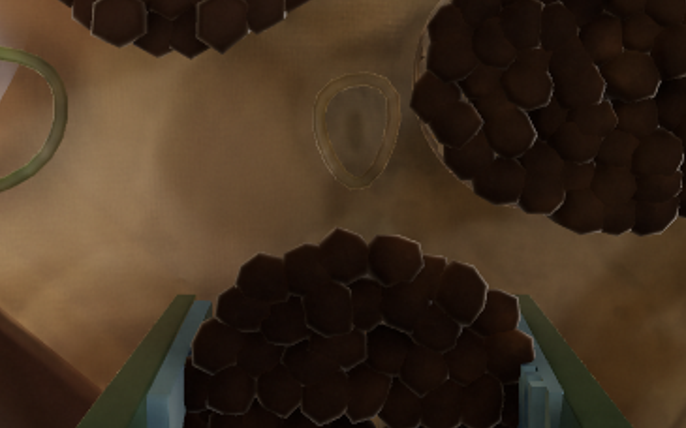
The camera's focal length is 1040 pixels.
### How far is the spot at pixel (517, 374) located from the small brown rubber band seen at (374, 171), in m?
I get 0.072 metres.

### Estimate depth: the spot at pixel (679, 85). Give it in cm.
Roughly 15.8 centimetres from the viewpoint.

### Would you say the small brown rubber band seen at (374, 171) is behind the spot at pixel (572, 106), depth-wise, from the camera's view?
yes

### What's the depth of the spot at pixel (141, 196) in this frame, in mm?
Estimated at 218 millimetres.

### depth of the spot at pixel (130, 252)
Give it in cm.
About 22.0 centimetres.

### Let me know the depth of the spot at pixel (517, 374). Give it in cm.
Looks like 15.0 centimetres.

